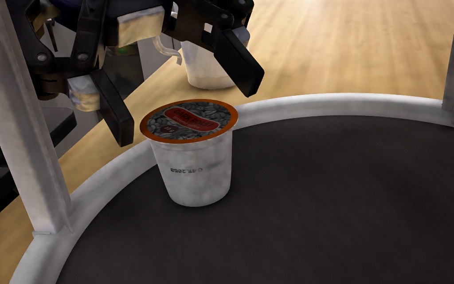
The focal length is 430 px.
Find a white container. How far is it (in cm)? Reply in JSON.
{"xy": [176, 143], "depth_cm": 20.1}
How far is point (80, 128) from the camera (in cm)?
158.9
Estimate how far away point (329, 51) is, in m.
0.494
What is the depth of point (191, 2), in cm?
25.3
